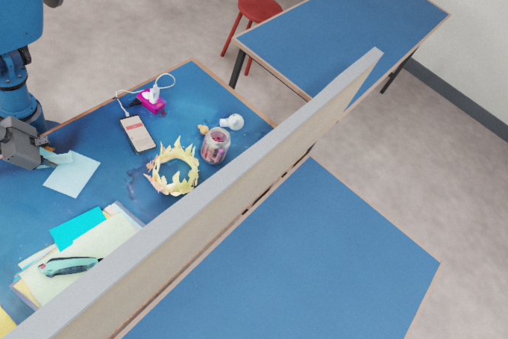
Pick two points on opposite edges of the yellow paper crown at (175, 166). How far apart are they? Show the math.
Real size ~ 18.6 cm
Edge pixels: (160, 191), (190, 144)
Size in the image = sqrt((190 - 160)**2 + (191 - 144)**2) = 56 px
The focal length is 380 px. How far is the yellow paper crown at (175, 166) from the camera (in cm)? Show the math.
Distance from the camera = focal length * real size / size in the image = 380 * 18.6 / 56 = 126.2 cm
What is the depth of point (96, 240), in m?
1.087
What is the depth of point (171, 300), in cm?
106.2
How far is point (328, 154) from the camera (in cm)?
260.8
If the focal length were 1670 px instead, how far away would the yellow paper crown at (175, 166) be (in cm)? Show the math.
Distance from the camera = focal length * real size / size in the image = 1670 * 18.6 / 56 = 554.7 cm
